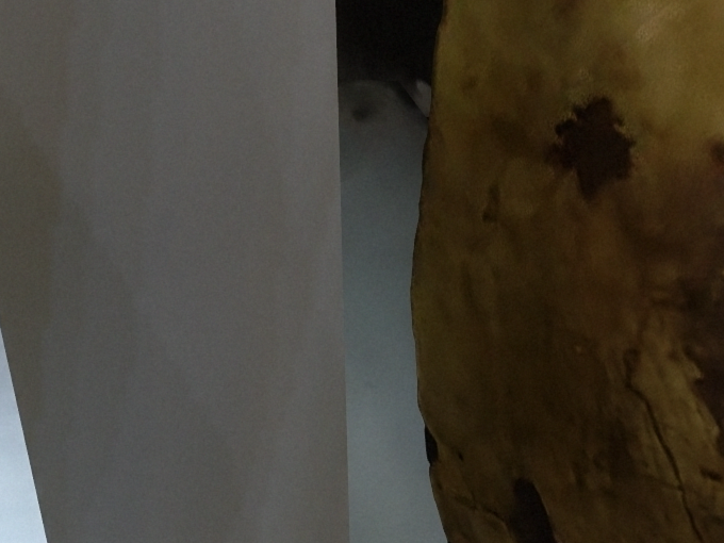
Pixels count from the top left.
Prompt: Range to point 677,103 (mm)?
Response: Close to 349 mm.

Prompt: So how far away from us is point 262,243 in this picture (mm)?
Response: I'd say 43 mm.

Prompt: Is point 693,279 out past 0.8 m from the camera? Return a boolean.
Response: False

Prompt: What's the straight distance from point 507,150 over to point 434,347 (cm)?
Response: Approximately 14.4 cm.

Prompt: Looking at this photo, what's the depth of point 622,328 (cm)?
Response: I'd say 39.5 cm.

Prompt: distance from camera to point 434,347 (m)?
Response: Somewhere near 0.552 m.

